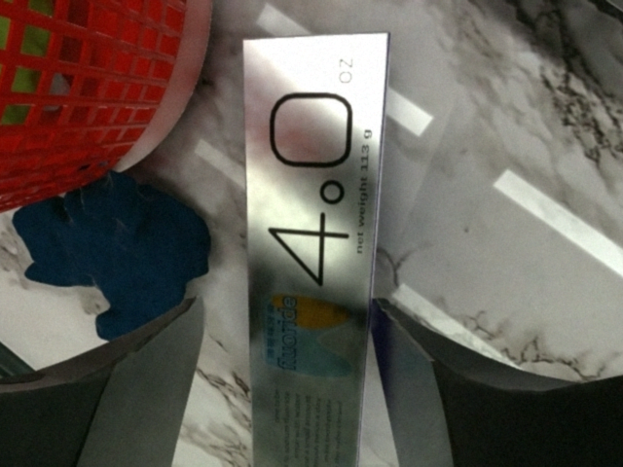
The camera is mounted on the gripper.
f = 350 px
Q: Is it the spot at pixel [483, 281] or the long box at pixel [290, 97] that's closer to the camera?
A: long box at pixel [290, 97]
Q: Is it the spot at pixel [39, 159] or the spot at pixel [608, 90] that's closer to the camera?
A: spot at pixel [39, 159]
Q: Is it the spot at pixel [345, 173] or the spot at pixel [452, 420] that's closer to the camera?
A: spot at pixel [452, 420]
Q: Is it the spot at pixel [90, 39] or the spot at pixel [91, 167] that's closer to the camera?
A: spot at pixel [90, 39]
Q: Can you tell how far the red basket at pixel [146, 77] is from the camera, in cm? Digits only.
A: 11.8
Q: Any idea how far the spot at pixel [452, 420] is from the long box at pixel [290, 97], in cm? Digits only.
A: 9.8
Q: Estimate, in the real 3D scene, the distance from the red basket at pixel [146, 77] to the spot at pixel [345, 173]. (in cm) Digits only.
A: 7.5
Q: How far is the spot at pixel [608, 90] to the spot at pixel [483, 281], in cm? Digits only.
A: 8.2
